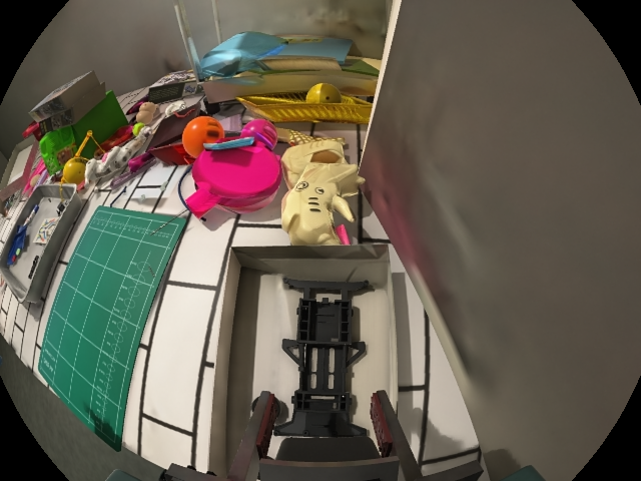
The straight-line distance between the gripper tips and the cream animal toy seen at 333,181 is 19.8cm.
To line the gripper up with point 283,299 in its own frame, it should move 3.6cm to the left and 3.2cm up.
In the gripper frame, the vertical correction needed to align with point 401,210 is 11.6cm up.
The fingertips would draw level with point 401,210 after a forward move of 11.2cm.
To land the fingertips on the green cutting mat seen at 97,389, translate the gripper 26.0cm to the left, 8.0cm down and 3.1cm forward.
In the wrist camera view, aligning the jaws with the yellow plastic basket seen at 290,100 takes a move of 5.5cm to the left and 33.0cm up.
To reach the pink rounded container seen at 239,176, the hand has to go left.
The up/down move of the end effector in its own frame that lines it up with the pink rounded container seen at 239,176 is 15.6cm up.
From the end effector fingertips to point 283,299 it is 11.8cm.
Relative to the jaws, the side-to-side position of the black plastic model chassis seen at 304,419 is 1.5cm to the left.
